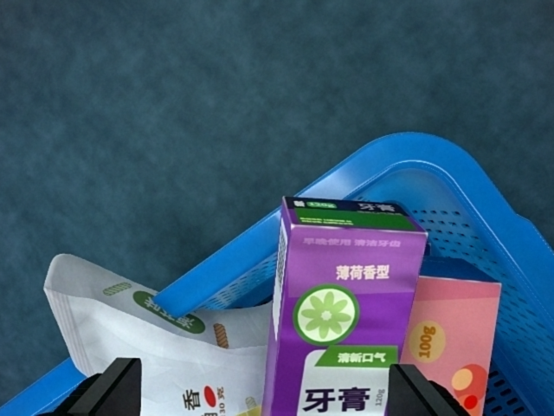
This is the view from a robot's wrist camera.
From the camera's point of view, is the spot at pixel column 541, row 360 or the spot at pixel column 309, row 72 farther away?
the spot at pixel column 309, row 72

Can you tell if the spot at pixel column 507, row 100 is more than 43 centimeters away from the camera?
no

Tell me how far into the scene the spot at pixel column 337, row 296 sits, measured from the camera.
~17.8 centimeters

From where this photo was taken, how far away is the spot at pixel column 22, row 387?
~38.5 centimeters

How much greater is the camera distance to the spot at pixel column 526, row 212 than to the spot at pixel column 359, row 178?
~8.6 centimeters

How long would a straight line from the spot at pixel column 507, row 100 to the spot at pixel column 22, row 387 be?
~45.4 centimeters

